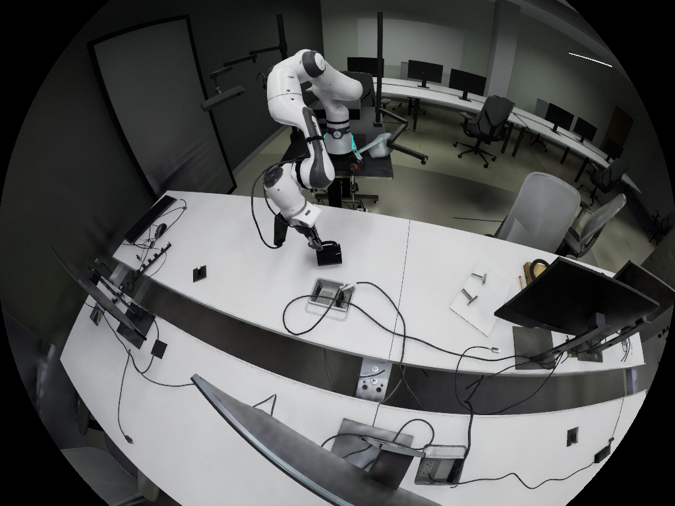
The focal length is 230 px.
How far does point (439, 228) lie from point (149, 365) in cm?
144.7

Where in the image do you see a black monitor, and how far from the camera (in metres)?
(556, 292), 0.420 metres

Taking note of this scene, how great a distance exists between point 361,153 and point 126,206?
6.373ft

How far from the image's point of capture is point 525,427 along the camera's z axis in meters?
0.471

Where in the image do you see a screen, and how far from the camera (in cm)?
(138, 321), 78.4 cm

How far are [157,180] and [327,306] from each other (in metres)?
1.829

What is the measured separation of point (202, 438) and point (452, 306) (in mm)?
1032

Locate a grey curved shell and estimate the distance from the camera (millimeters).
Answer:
[377,146], 1114 millimeters

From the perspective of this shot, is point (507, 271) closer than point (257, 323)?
No

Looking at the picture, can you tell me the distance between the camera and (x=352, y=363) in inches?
54.23

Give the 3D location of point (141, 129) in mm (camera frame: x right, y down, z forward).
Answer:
(-1528, -963, 1192)

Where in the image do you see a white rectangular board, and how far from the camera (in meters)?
[481,295], 0.823 meters

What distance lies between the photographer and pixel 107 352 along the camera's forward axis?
2.215ft

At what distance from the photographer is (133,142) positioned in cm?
116.6

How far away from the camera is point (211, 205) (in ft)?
4.164

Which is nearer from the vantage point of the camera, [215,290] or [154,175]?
[215,290]

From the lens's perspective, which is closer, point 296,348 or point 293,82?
point 293,82

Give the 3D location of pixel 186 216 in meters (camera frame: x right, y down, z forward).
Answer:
(-0.934, -0.226, 1.230)

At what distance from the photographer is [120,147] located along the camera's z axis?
3.848 ft

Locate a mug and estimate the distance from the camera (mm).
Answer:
(333, 254), 900 mm

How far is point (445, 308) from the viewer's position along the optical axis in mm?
810

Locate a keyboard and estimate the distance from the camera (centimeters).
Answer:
[145, 219], 122.9 centimeters

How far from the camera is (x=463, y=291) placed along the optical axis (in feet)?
2.732
